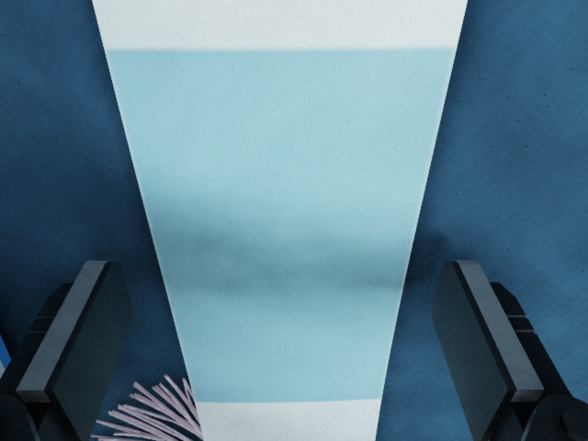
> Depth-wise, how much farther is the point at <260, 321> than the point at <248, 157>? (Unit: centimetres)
3.5 cm
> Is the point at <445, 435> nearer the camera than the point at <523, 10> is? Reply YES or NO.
NO
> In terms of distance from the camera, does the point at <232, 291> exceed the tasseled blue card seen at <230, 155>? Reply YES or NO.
YES
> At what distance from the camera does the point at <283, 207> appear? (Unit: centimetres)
10.8 cm
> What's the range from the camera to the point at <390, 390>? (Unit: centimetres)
16.2 cm
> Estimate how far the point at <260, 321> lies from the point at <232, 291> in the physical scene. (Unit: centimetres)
1.5 cm
